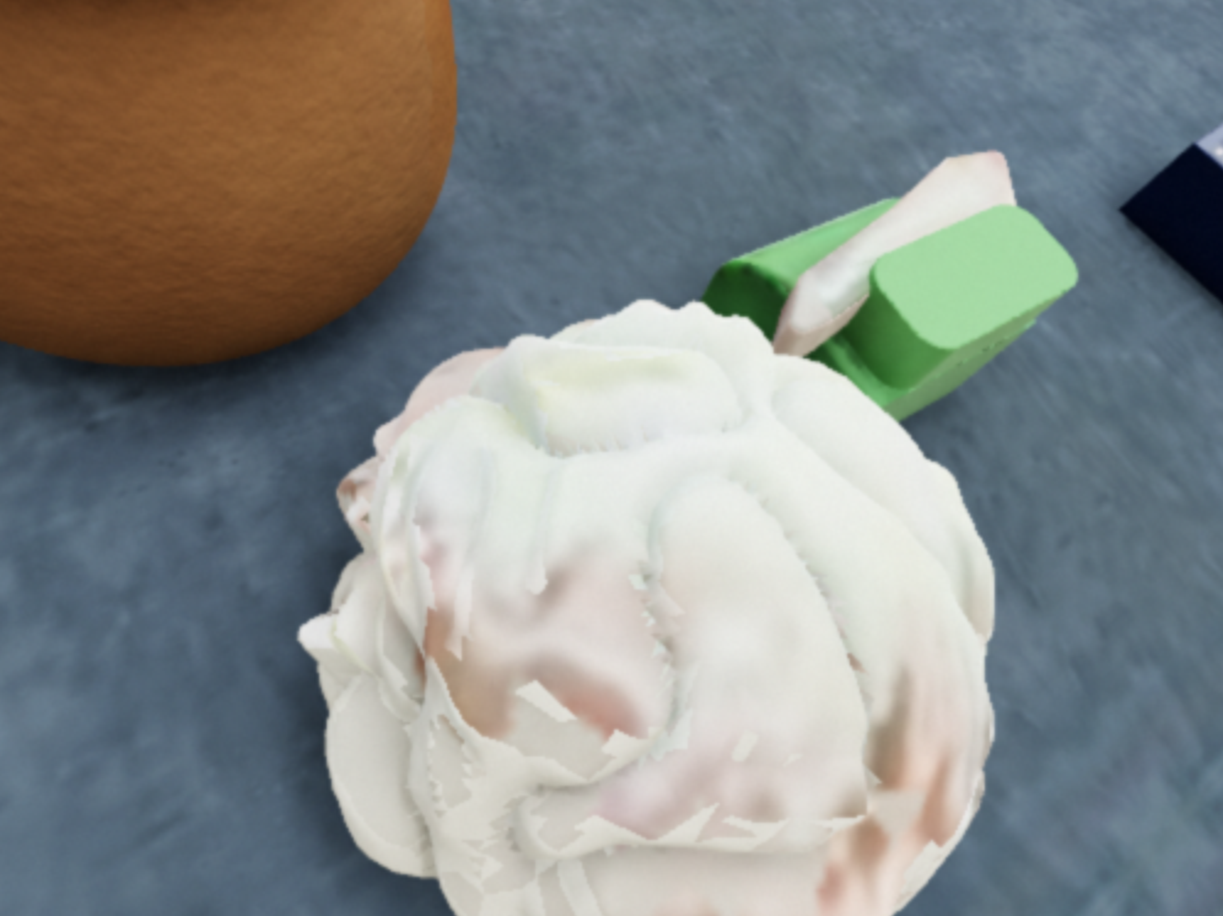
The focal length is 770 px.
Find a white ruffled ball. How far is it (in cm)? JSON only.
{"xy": [622, 516], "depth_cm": 10.3}
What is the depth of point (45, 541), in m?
0.17
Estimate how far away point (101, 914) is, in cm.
14.7
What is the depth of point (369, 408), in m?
0.20
